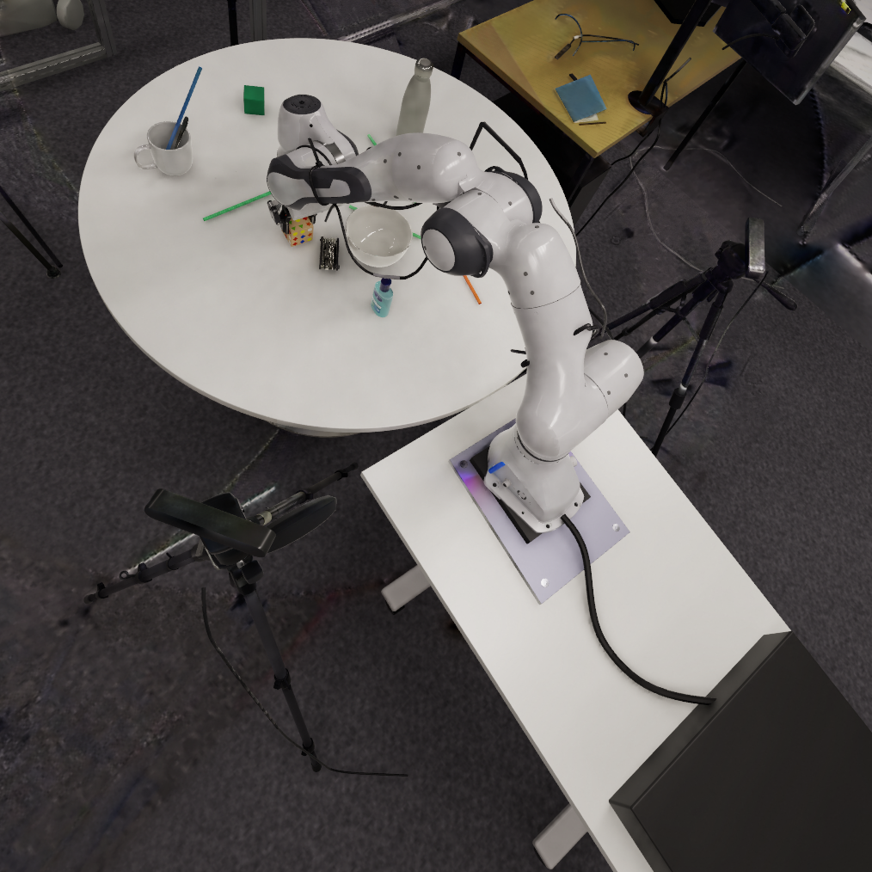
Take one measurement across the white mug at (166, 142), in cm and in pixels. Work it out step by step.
Real size ≈ 11.2 cm
Edge pixels: (160, 170), (171, 121)
Apparent size = √((171 − 160)² + (170 − 121)²) = 50 px
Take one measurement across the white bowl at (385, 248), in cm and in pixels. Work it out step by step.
Real size ≈ 15.0 cm
Edge pixels: (345, 230), (410, 243)
Apparent size = √((410 − 345)² + (243 − 230)²) = 66 px
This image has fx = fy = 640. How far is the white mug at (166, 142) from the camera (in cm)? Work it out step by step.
Depth = focal length × real size / apparent size = 640 × 11.2 / 50 = 143.4 cm
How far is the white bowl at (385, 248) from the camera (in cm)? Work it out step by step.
Depth = focal length × real size / apparent size = 640 × 15.0 / 66 = 145.5 cm
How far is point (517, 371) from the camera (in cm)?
147.6
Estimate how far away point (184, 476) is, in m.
1.897
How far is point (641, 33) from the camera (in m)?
2.254
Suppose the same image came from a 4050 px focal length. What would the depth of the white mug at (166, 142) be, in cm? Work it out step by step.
Depth = focal length × real size / apparent size = 4050 × 11.2 / 50 = 907.2 cm
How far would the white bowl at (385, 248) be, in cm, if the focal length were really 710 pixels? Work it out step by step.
Depth = focal length × real size / apparent size = 710 × 15.0 / 66 = 161.4 cm
